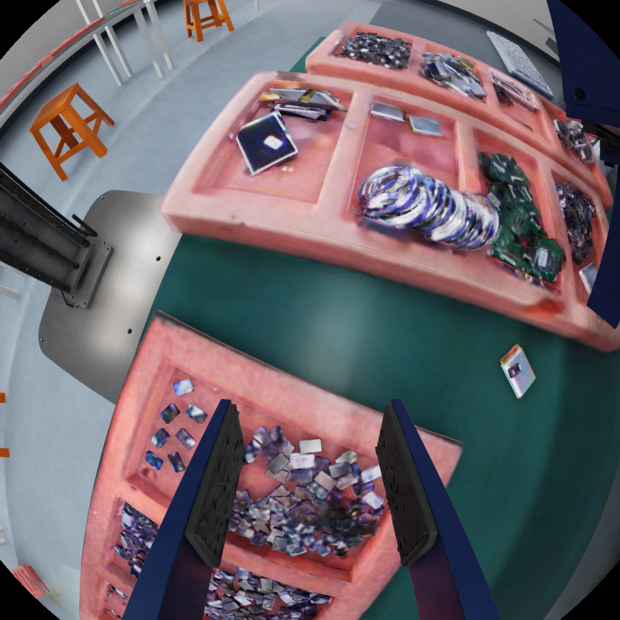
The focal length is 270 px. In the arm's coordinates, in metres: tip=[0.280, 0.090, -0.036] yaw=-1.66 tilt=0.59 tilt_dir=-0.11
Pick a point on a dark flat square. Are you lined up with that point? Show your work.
Dark flat square: at (268, 142)
Going straight down, the gripper lands at: (309, 412)
Gap right in the picture ≈ -0.035 m
Gap up in the picture ≈ 0.208 m
Picture right, in the arm's axes = (cos(yaw), sin(yaw)) = (cos(-1.66), sin(-1.66)) = (-0.089, -0.996)
Picture up, in the arm's axes = (-sin(yaw), cos(yaw)) = (0.996, -0.089)
Move = gap right × picture right + gap up × picture up = -0.035 × (-0.089, -0.996) + 0.208 × (0.996, -0.089) = (0.210, 0.016) m
Goal = tip + move = (0.280, 0.090) + (0.210, 0.016) = (0.490, 0.106) m
Length of the move = √(0.210² + 0.016²) = 0.211 m
Lined up (within 0.02 m)? 0.211 ≥ 0.02, so no
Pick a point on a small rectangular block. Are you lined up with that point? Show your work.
Small rectangular block: at (422, 128)
Going straight down, the gripper lands at: (309, 412)
Gap right in the picture ≈ 0.114 m
Gap up in the picture ≈ 0.249 m
Picture right, in the arm's axes = (cos(yaw), sin(yaw)) = (cos(-1.66), sin(-1.66)) = (-0.089, -0.996)
Picture up, in the arm's axes = (-sin(yaw), cos(yaw)) = (0.996, -0.089)
Move = gap right × picture right + gap up × picture up = 0.114 × (-0.089, -0.996) + 0.249 × (0.996, -0.089) = (0.238, -0.136) m
Goal = tip + move = (0.280, 0.090) + (0.238, -0.136) = (0.518, -0.046) m
Length of the move = √(0.238² + (-0.136)²) = 0.274 m
Lined up (within 0.02 m)? 0.274 ≥ 0.02, so no
